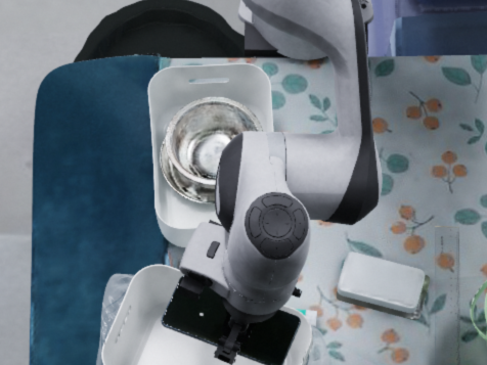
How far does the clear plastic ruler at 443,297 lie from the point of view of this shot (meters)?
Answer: 2.61 m.
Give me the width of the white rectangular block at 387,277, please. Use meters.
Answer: 0.07 m.
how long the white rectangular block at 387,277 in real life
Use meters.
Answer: 0.12 m.
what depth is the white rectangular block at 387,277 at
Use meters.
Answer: 2.60 m.
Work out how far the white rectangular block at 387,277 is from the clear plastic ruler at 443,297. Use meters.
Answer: 0.08 m.
